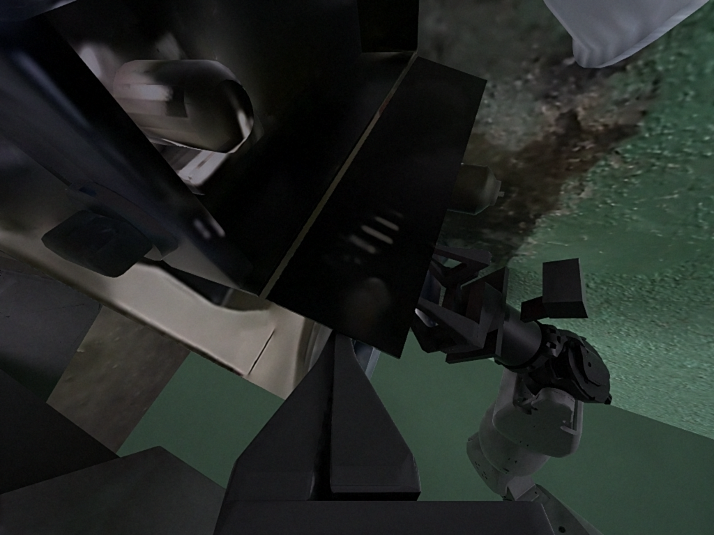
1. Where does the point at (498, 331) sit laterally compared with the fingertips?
I need to move sideways to line up with the point at (498, 331), and the move is 13.8 cm to the right.
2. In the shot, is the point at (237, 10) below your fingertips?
No.
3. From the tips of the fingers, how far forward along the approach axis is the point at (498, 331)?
The remaining forward travel before the fingers are even with the point at (498, 331) is 7.0 cm.
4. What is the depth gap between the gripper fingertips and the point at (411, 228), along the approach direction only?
Along where the gripper points, the separation between its tips and the point at (411, 228) is 3.4 cm.
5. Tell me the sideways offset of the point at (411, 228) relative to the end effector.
The TCP must translate sideways to align with the point at (411, 228), by 3.7 cm to the right.
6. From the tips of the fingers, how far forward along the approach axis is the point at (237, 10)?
Ignoring sideways offset, the point at (237, 10) is ahead of the fingertips along the tool axis by 8.3 cm.
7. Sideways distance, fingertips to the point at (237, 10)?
The left/right gap between the gripper fingers and the point at (237, 10) measures 4.8 cm to the left.
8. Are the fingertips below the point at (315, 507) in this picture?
No.
